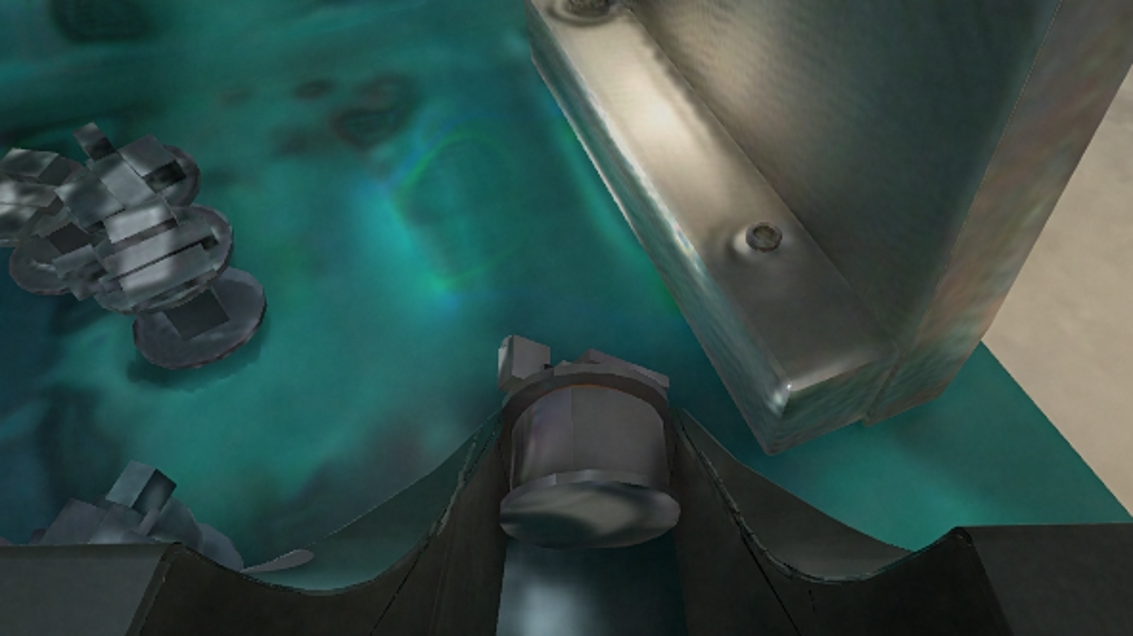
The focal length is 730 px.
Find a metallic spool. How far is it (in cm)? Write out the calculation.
Location: (595, 499)
Opposite edges: (512, 442), (665, 440)
Size in pixels = √((665 - 512)² + (442 - 440)²) = 153 px
Actual size ≈ 2.8 cm
Distance = focal length × actual size / size in pixels = 730 × 2.8 / 153 = 13.4 cm
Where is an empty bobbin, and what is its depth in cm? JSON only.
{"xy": [169, 303], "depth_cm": 15.1}
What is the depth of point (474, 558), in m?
0.11
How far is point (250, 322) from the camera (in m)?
0.17
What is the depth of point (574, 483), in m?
0.12
